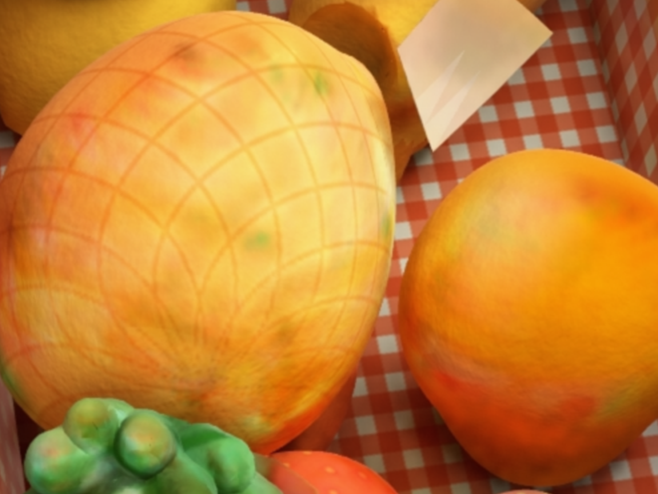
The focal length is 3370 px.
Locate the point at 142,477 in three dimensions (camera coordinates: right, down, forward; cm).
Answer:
(-3.1, 3.9, 56.7)

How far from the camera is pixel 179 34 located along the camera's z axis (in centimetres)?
60.6

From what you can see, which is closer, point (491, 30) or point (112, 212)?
point (112, 212)

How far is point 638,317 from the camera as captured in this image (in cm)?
60.1

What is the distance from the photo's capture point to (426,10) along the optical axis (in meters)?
0.654

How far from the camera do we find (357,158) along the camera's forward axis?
60.7 cm

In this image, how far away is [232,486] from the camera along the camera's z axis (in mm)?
575

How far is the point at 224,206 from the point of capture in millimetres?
585

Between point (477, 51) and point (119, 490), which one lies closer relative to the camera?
point (119, 490)

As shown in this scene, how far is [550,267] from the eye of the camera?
1.955 ft

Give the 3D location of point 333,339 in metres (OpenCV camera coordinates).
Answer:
(0.001, 0.017, 0.599)

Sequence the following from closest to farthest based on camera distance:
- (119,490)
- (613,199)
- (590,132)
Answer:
(119,490)
(613,199)
(590,132)

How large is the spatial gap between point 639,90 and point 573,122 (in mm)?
20

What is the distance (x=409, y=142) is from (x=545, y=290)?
0.096 meters

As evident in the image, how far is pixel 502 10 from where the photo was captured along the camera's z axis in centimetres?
62.4

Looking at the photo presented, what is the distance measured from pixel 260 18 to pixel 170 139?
0.124 ft
